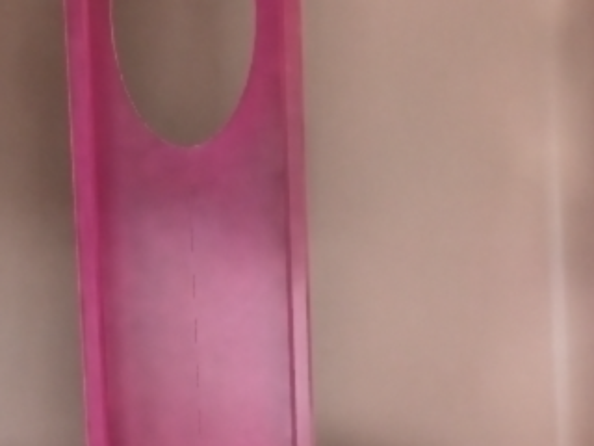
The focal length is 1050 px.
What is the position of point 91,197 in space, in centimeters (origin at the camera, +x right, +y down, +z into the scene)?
(-2.0, -0.3, 10.4)

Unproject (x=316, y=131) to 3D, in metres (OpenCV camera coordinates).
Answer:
(0.002, -0.013, 0.155)

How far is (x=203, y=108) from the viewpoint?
5.94 inches

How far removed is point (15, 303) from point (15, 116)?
2.6 cm

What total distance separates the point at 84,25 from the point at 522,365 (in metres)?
0.091

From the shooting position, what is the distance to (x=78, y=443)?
0.145 meters

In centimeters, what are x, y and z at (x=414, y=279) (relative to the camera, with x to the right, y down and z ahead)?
(1.7, 0.8, 15.9)

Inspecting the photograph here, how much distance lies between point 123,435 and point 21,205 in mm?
49

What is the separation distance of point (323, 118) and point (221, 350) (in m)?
0.056

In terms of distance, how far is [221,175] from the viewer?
10.8 cm

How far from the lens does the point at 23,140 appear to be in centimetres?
14.4

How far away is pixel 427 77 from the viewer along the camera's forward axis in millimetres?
160

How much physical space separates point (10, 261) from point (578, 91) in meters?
0.086

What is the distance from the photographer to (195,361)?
108 millimetres

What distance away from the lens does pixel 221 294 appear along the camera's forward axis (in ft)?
0.355

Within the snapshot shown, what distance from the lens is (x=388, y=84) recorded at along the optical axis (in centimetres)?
15.8

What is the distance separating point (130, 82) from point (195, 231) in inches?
1.85

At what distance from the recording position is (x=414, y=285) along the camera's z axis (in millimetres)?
159
